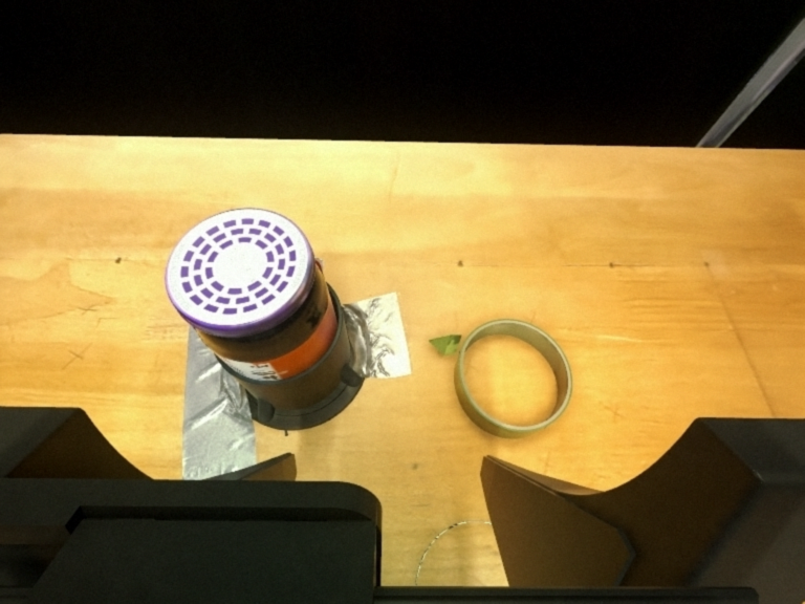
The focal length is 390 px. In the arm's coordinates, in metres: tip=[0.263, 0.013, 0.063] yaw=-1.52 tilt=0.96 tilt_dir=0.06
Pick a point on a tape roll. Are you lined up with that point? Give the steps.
Tape roll: pixel (498, 429)
Where the gripper would land if lowered straight down: (388, 477)
Offset right in the picture ≈ 0.073 m
Offset up in the picture ≈ 0.030 m
Picture right, in the arm's axes = (cos(yaw), sin(yaw)) = (cos(-1.52), sin(-1.52)) = (0.051, -0.999)
Picture up, in the arm's axes = (-sin(yaw), cos(yaw)) = (0.999, 0.051)
Move = offset right × picture right + offset up × picture up = 0.073 × (0.051, -0.999) + 0.030 × (0.999, 0.051) = (0.034, -0.071) m
New position = tip + move = (0.263, 0.013) + (0.034, -0.071) = (0.297, -0.058) m
Length of the move = √(0.034² + (-0.071)²) = 0.079 m
Lined up (within 0.02 m)? 0.079 ≥ 0.02, so no
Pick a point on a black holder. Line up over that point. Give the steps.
Black holder: pixel (333, 385)
Where the gripper would land if lowered straight down: (388, 477)
Offset right in the picture ≈ -0.040 m
Offset up in the picture ≈ 0.058 m
Picture right, in the arm's axes = (cos(yaw), sin(yaw)) = (cos(-1.52), sin(-1.52)) = (0.051, -0.999)
Picture up, in the arm's axes = (-sin(yaw), cos(yaw)) = (0.999, 0.051)
Move = offset right × picture right + offset up × picture up = -0.040 × (0.051, -0.999) + 0.058 × (0.999, 0.051) = (0.056, 0.043) m
New position = tip + move = (0.263, 0.013) + (0.056, 0.043) = (0.319, 0.056) m
Length of the move = √(0.056² + 0.043²) = 0.071 m
Lined up to begin with (within 0.02 m)? 0.071 ≥ 0.02, so no
